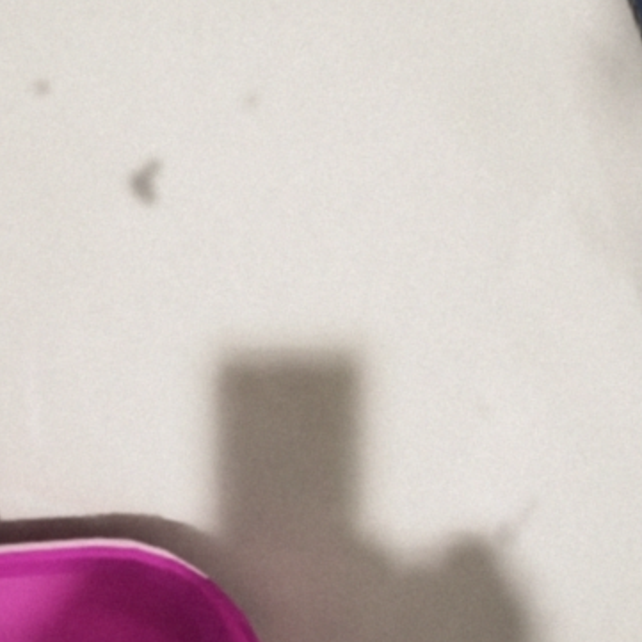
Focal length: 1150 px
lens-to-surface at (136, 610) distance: 21.1 cm
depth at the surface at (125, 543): 19.9 cm
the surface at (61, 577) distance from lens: 20.9 cm
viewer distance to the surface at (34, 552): 18.7 cm
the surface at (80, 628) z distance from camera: 20.9 cm
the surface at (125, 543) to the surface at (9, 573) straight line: 2.4 cm
